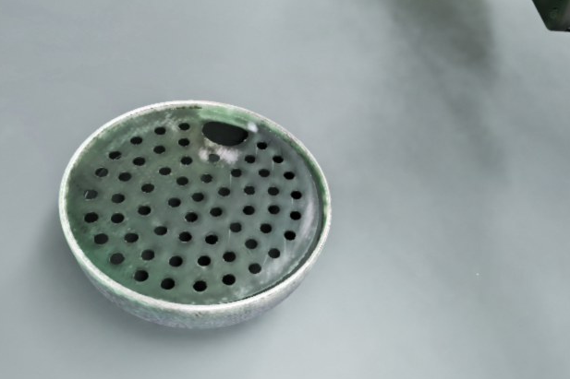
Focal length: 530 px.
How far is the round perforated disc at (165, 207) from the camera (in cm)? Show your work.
Real size ≈ 8.2 cm
Endpoints: (66, 207), (318, 207)
Apparent size = 318 - 66 = 252 px
Depth = focal length × real size / apparent size = 530 × 8.2 / 252 = 17.2 cm
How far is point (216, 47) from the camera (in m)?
0.279
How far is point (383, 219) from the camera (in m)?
0.241
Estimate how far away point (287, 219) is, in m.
0.185
